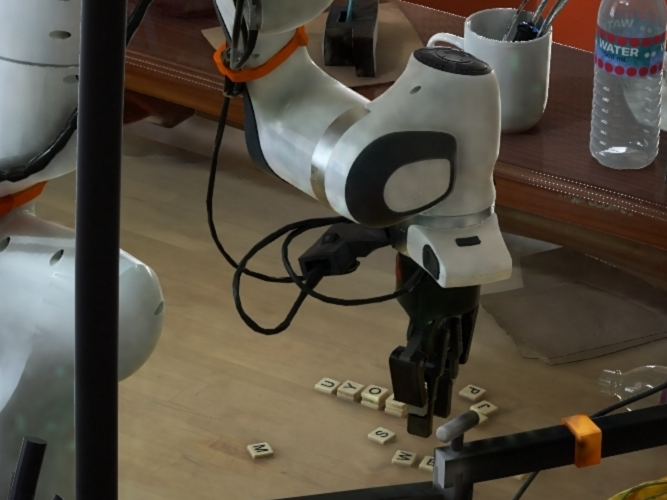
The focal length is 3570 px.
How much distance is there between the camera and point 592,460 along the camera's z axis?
8.209ft

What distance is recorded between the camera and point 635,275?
132.61 inches

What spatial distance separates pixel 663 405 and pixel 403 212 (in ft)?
1.596

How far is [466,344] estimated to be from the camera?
3.175m

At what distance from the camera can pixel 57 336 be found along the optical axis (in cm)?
268.2

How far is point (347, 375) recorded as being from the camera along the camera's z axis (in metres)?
3.303

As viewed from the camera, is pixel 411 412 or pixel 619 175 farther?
pixel 619 175

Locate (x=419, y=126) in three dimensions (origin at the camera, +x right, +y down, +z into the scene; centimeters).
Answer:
(7.2, -10.3, 296.7)

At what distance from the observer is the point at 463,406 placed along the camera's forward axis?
3259 millimetres

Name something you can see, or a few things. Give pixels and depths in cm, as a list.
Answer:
- water bottle (633,139): 332.4 cm

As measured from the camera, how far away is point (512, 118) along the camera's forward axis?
133.45 inches

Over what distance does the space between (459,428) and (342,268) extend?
0.609 meters

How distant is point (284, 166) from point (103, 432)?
0.672 m

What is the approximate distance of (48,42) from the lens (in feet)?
8.656

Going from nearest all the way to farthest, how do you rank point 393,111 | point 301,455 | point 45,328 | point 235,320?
point 45,328, point 393,111, point 301,455, point 235,320

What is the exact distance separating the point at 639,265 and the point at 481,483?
13.08 inches

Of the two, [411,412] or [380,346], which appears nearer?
[411,412]

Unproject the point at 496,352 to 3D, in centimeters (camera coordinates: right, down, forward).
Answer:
(15.3, 9.6, 335.0)
